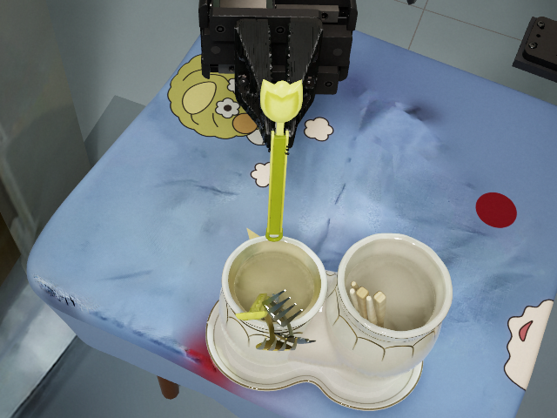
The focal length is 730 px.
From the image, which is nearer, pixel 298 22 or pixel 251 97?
pixel 298 22

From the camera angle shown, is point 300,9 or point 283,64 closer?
point 300,9

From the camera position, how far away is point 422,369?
0.656m

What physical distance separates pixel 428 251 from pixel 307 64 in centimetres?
19.2

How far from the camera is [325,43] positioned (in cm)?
48.2

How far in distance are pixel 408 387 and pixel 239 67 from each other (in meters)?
0.332

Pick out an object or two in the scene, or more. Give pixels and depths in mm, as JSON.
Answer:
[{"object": "gold fork", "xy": [270, 342], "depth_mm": 516}, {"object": "yellow green utensil", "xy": [273, 102], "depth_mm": 412}, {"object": "silver fork", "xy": [274, 316], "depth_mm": 530}, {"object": "beige chopstick", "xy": [361, 302], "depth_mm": 475}]

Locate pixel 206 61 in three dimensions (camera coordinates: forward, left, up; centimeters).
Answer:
(49.2, 4.8, 9.9)

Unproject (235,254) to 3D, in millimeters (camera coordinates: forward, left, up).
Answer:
(588, 35, -37)

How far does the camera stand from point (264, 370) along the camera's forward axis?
2.159 feet

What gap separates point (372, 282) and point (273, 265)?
0.088 metres

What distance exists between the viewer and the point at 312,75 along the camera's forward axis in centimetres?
48.4

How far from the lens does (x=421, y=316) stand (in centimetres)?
62.6

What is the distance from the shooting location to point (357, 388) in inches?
25.75

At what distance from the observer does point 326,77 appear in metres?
0.499

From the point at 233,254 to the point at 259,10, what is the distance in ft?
0.680

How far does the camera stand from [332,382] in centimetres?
65.5
